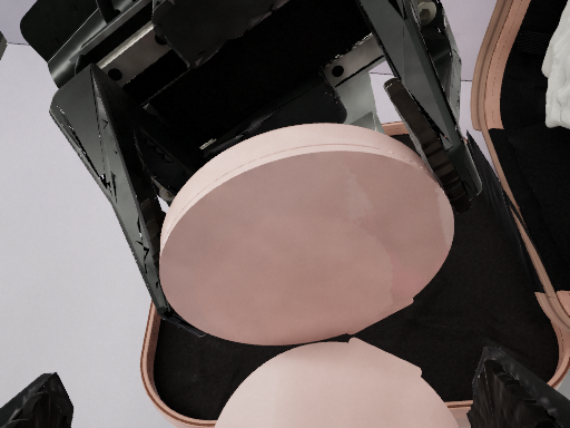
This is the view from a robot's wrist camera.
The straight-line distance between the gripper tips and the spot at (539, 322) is 41 centimeters.
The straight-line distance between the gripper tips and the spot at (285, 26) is 10 centimeters.
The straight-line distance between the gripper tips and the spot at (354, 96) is 12 centimeters.
